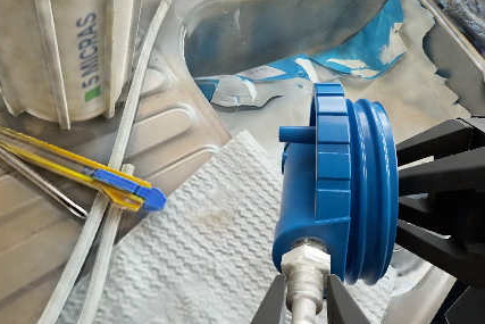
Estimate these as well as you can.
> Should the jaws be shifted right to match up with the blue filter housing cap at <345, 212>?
yes
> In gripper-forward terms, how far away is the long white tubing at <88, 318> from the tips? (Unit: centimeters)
6.4 centimeters
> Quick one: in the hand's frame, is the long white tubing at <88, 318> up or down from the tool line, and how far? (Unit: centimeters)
9.0 centimeters down
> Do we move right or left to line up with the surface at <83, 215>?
left
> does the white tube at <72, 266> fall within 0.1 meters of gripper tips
no
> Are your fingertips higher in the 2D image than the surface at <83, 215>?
no
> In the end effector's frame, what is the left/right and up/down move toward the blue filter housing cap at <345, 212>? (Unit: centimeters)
1.5 centimeters to the right, then 2.3 centimeters up
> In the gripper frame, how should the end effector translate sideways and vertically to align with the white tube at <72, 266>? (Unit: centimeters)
14.6 centimeters to the left, then 6.2 centimeters down
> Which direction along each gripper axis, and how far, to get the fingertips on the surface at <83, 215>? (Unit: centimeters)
15.2 centimeters to the left, then 4.5 centimeters down, then 11.0 centimeters forward
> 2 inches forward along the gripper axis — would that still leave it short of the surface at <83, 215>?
yes
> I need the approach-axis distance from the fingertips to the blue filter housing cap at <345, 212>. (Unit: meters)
0.013 meters
